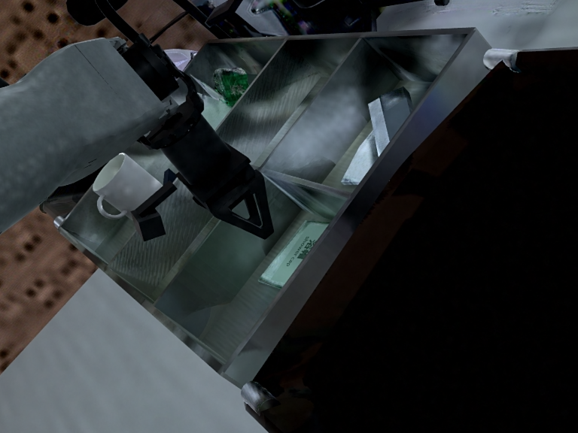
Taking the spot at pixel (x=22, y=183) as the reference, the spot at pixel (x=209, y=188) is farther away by 235 millimetres.
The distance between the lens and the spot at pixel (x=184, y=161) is 822 millimetres.
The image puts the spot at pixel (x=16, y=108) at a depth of 598 millimetres.
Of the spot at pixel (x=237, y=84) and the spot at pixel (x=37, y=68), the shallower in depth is the spot at pixel (x=37, y=68).
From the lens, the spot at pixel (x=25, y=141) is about 585 millimetres away.
